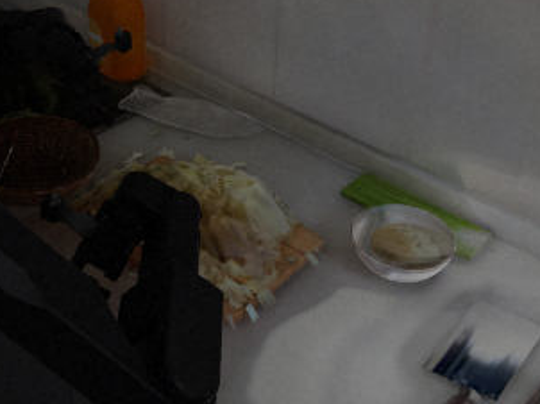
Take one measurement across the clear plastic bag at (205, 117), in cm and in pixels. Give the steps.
Physical span ≈ 28.6 cm
Edges: (125, 97), (260, 131)
Apparent span = √((260 − 125)² + (131 − 97)²) = 139 px
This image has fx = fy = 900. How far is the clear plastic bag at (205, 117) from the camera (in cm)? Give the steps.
Depth = focal length × physical span / apparent span = 900 × 28.6 / 139 = 185.2 cm
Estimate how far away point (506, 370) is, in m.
1.228
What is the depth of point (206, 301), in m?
1.018
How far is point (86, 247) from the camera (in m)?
1.191
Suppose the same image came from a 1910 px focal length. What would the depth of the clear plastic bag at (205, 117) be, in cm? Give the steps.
Depth = focal length × physical span / apparent span = 1910 × 28.6 / 139 = 393.0 cm
